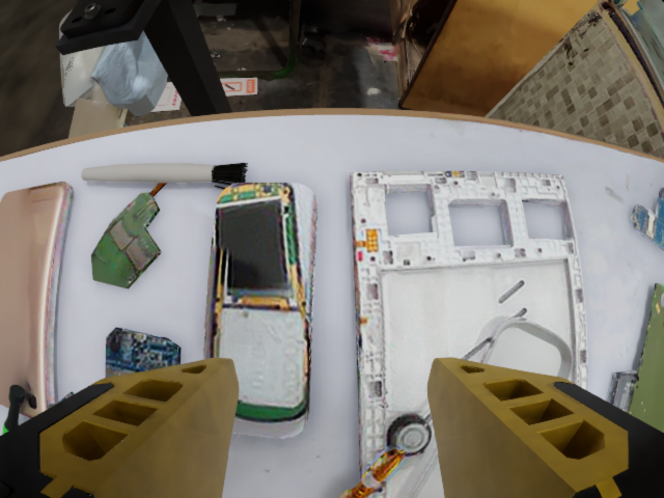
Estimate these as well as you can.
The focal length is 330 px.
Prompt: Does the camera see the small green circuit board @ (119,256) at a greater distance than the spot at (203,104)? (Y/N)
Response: N

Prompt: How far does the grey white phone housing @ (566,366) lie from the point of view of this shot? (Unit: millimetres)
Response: 133 millimeters

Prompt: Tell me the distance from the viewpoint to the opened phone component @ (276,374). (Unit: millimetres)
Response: 136 millimeters

